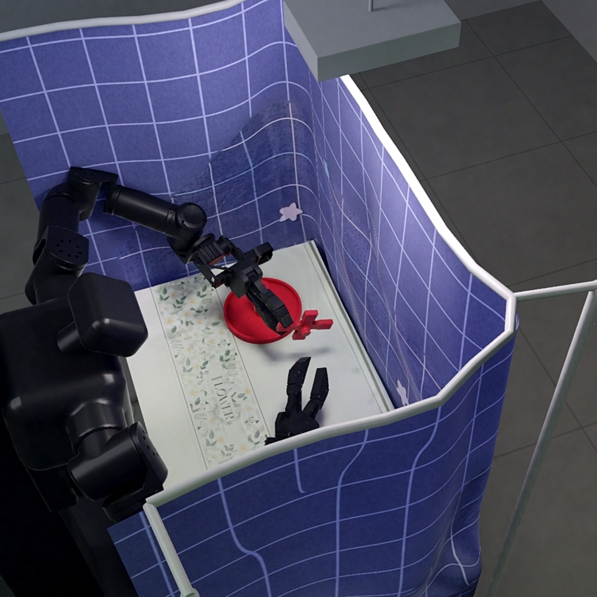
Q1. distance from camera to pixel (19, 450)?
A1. Approx. 1.66 m

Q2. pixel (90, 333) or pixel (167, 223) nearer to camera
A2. Pixel (90, 333)

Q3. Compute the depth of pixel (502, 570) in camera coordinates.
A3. Approx. 2.13 m

